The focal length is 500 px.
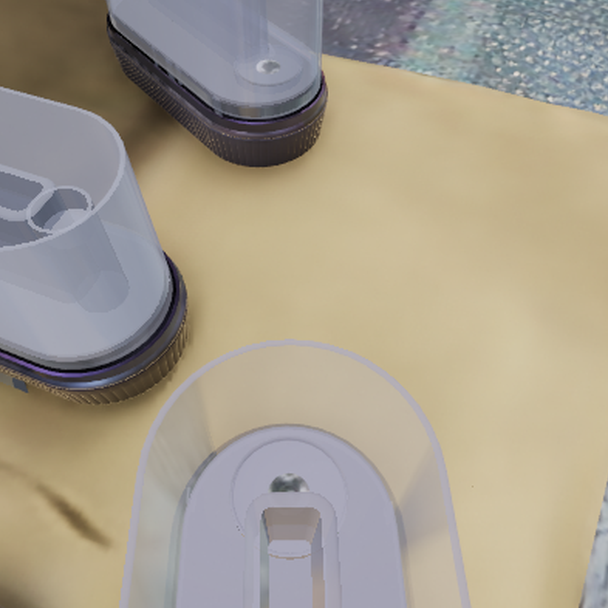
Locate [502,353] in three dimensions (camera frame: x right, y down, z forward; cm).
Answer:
(8.9, 2.4, 23.0)

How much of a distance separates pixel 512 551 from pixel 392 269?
0.14 meters

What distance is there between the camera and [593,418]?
0.700ft

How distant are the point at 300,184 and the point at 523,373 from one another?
15.3cm

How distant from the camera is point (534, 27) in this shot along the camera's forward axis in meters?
0.40

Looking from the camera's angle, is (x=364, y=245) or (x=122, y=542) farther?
(x=364, y=245)

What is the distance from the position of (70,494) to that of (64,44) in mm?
327

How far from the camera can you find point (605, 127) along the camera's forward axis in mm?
312

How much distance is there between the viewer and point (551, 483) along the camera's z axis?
0.20m

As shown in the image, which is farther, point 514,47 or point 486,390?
point 514,47

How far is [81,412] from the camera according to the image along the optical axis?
20.9 cm

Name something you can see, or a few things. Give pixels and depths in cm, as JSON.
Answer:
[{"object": "translucent tank", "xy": [3, 178], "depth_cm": 17.2}]

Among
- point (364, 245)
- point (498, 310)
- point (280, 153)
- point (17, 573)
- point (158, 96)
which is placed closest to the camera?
point (17, 573)

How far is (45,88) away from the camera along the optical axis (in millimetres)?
339

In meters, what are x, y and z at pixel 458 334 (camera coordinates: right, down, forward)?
(0.071, 0.016, 0.235)

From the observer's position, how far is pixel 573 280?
25.0cm

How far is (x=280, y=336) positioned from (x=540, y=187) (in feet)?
0.54

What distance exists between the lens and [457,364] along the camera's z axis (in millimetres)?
227
